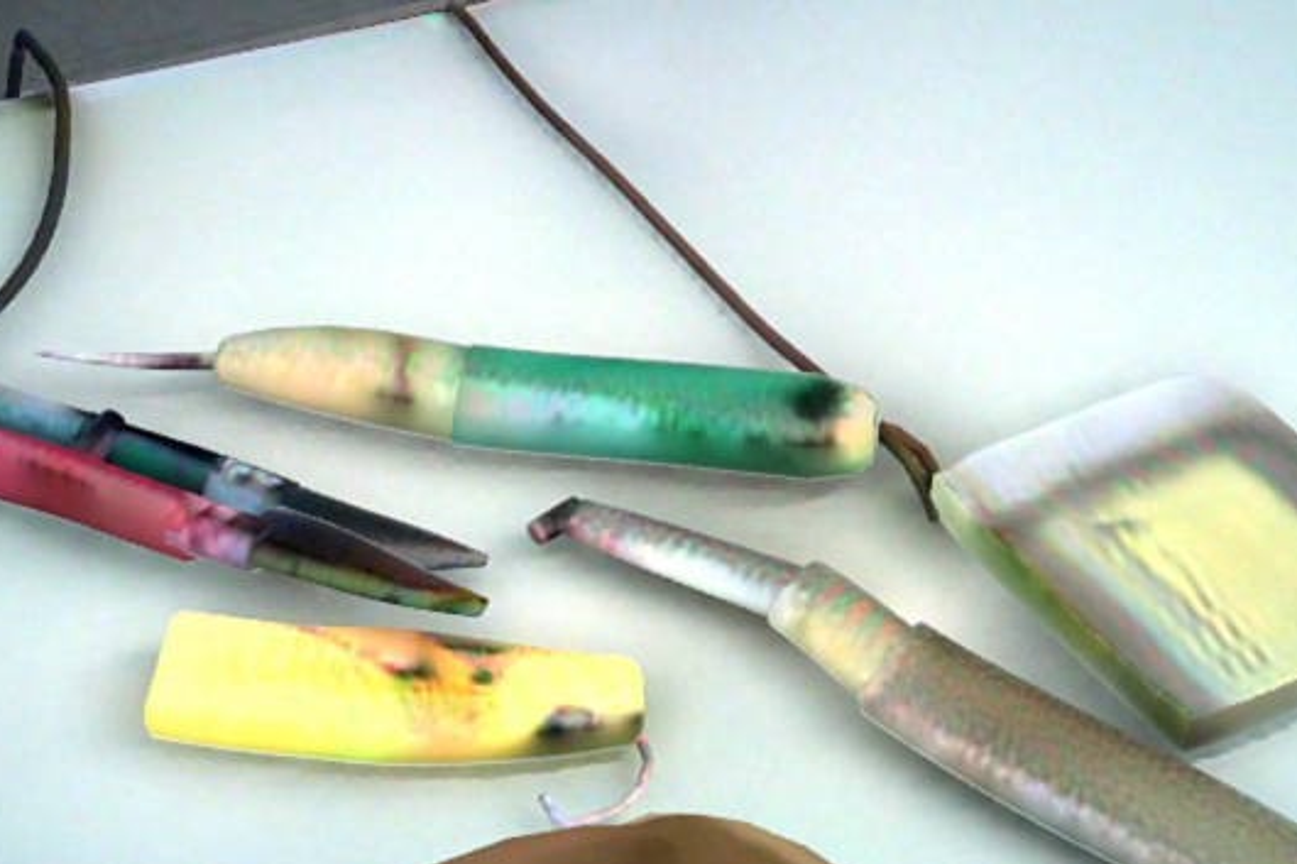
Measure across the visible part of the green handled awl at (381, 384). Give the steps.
Actual size ≈ 13.4 cm
Endpoints: (38, 350), (878, 434)
Size in pixels = √((878 − 38)² + (434 − 350)²) = 844 px
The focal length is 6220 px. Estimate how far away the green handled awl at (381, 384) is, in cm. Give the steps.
Depth = focal length × actual size / size in pixels = 6220 × 13.4 / 844 = 98.8 cm
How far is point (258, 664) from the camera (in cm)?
93.8
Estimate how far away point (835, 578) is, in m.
0.964
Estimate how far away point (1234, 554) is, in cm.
97.2
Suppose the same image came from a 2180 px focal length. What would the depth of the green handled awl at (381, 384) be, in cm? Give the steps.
Depth = focal length × actual size / size in pixels = 2180 × 13.4 / 844 = 34.6 cm
